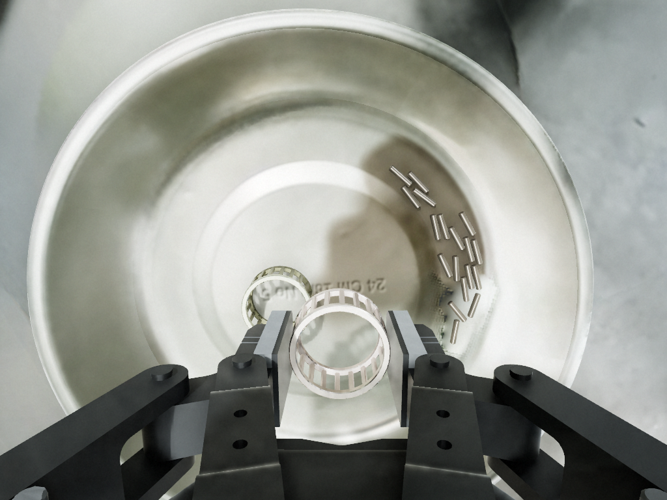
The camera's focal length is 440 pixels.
How much distance separates the camera from the needle roller cage ring at (380, 327)? (Unit: centimetres) No need to be exact. Write numbers in words.
Answer:
fourteen centimetres
How much distance separates the camera from pixel (479, 257)? (Unit: centimetres) No need to be exact. Write numbers in words.
Answer:
twenty-two centimetres
How much distance separates the camera from pixel (150, 221)? (Unit: centimetres) No need to be exact. Write numbers in words.
Answer:
twenty-two centimetres
How much distance separates the camera from pixel (637, 351)? (Unit: centimetres) No need to be exact. Write numbers in words.
Answer:
twenty-four centimetres
How much distance separates the camera from pixel (70, 280)? (Unit: centimetres) No need to be exact. Write numbers in words.
Answer:
twenty centimetres
How much distance separates the camera from pixel (222, 75)? (Unit: centimetres) No need to be exact. Write numbers in words.
Answer:
eighteen centimetres
Guess how far pixel (144, 275) is from the lens. (Unit: centimetres) No need to be exact. Write numbers in words.
Answer:
twenty-three centimetres
Give the 3D distance separating the needle roller cage ring at (380, 327) and pixel (144, 275). (Unit: centimetres) No need to be exact. Write numbers in words.
Answer:
fourteen centimetres
